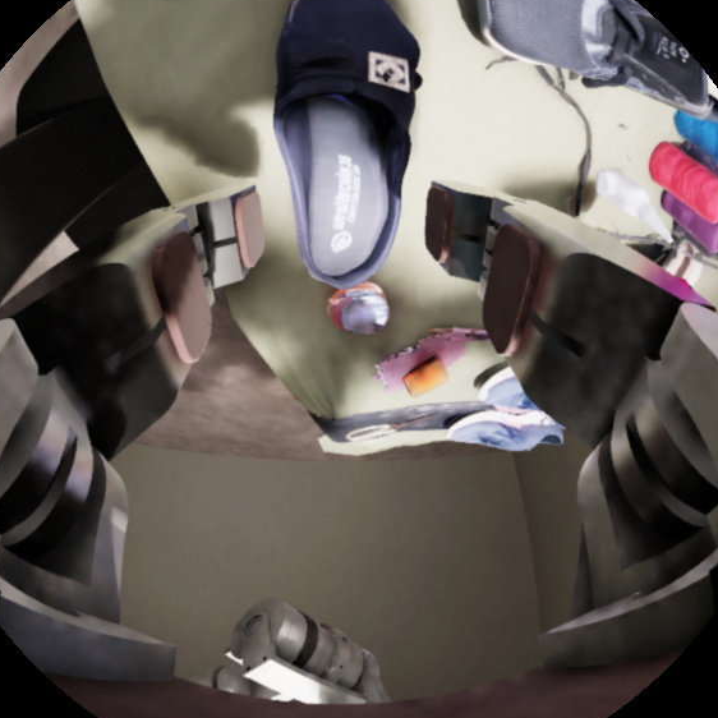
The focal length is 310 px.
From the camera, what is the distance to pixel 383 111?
15.8 cm

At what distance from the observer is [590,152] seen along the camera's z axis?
0.581ft

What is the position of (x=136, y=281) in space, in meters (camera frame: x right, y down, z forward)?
(-0.040, -0.014, 0.044)

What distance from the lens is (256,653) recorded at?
17.2cm

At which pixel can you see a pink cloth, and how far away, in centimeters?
(408,359), 40.1 centimeters

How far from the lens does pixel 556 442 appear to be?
54.6cm

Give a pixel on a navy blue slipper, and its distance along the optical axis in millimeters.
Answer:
(335, 77), 120 millimeters

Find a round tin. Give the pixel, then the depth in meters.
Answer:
[359, 307], 0.314 meters

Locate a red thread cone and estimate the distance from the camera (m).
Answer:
(658, 179), 0.172 m

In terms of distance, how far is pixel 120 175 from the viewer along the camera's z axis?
290mm

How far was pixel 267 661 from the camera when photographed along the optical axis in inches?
6.26

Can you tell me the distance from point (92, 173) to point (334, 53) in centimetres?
35.4

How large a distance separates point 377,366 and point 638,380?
37.7cm

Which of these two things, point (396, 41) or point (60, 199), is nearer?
point (396, 41)

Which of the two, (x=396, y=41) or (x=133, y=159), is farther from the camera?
(x=133, y=159)

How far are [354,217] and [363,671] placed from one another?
17.27 inches

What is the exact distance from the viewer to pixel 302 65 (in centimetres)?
11.5

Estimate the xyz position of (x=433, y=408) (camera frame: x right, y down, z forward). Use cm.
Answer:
(13.6, 9.0, 54.7)

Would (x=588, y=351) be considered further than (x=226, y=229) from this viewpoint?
No

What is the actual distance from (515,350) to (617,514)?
42 millimetres

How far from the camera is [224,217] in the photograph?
0.307ft
